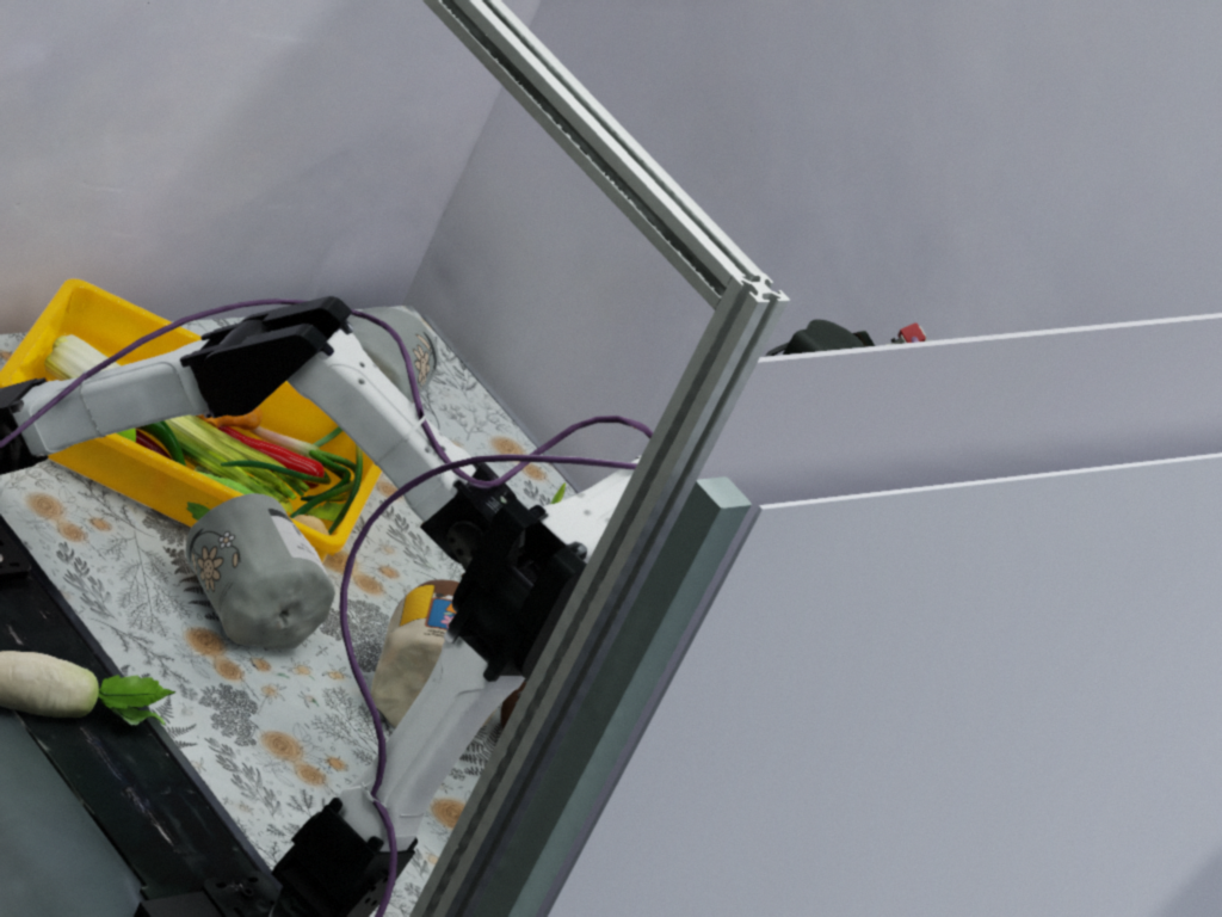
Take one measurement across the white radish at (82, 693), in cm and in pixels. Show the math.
Real size ≈ 4.3 cm
Edges: (78, 717), (88, 669)
Size in pixels = √((88 - 78)² + (717 - 669)²) = 49 px
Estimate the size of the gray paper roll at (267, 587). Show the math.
Real size ≈ 15.4 cm
Edges: (222, 502), (299, 645)
Size in pixels = √((299 - 222)² + (645 - 502)²) = 162 px
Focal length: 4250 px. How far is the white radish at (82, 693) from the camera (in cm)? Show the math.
Depth = focal length · real size / size in pixels = 4250 · 4.3 / 49 = 373.0 cm
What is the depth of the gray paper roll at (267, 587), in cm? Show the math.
Depth = focal length · real size / size in pixels = 4250 · 15.4 / 162 = 404.0 cm
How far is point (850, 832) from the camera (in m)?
3.219
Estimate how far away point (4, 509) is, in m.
4.055
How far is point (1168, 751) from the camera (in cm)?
345.1
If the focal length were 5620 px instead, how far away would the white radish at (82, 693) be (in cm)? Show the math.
Depth = focal length · real size / size in pixels = 5620 · 4.3 / 49 = 493.2 cm
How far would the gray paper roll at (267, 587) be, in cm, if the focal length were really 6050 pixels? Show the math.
Depth = focal length · real size / size in pixels = 6050 · 15.4 / 162 = 575.1 cm
